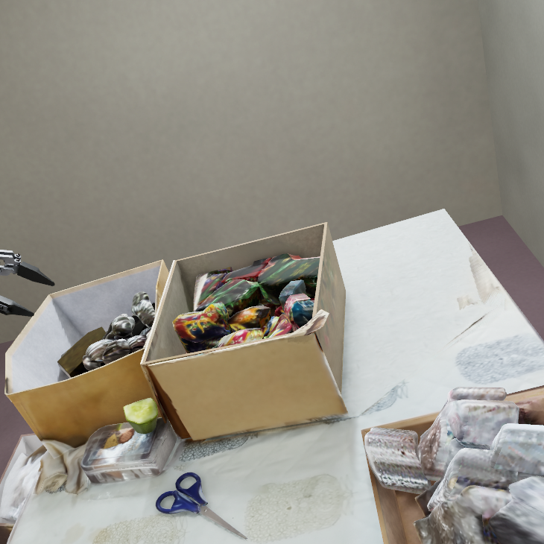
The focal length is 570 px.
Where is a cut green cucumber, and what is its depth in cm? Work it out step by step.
Position in the image: (143, 412)
Endpoints: (137, 401), (148, 432)
Apparent size = sqrt((148 - 137)**2 + (432 - 401)**2) = 33 px
Actual size ~ 4.9 cm
Distance from the camera = focal length * actual size / apparent size = 570 * 4.9 / 33 = 84.6 cm
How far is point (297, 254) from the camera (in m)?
1.04
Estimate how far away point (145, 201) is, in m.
2.74
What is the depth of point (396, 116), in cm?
244.2
